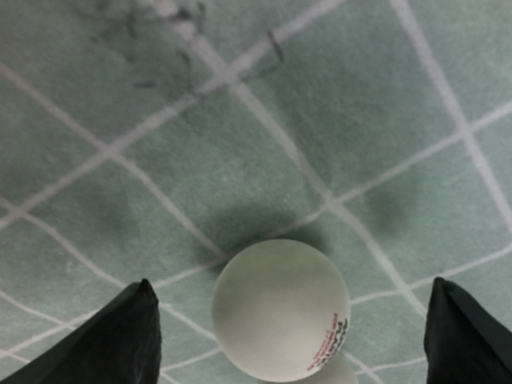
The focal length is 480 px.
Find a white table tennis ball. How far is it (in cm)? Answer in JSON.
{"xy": [253, 319], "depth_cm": 11.9}
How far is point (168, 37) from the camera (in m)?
0.10
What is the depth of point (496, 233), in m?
0.14
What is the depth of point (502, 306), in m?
0.17
